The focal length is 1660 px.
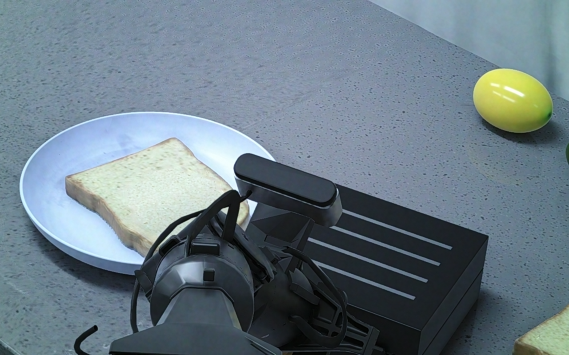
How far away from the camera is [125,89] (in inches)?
61.25

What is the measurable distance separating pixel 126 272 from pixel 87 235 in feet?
0.243

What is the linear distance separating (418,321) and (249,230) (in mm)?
177

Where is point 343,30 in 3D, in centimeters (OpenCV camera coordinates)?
(6.0, -14.9, 167.6)

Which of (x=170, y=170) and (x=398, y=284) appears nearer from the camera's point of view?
(x=398, y=284)

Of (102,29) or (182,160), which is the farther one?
(102,29)

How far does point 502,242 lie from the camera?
1395 millimetres

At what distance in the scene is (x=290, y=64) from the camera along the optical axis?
1.614 m

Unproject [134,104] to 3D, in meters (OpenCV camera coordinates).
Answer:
(-0.139, -0.068, 1.536)

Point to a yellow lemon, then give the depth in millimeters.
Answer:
(509,108), 1503 millimeters

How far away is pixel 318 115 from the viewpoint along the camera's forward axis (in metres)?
1.541

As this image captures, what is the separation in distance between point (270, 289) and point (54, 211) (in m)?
0.400

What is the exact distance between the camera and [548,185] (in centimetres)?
147.1

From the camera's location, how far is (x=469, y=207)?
4.709 ft

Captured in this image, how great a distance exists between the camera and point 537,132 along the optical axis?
154.2 cm

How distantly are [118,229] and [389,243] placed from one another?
8.95 inches

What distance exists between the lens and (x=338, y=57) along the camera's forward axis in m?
1.631

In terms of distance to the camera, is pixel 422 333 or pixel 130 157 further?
pixel 130 157
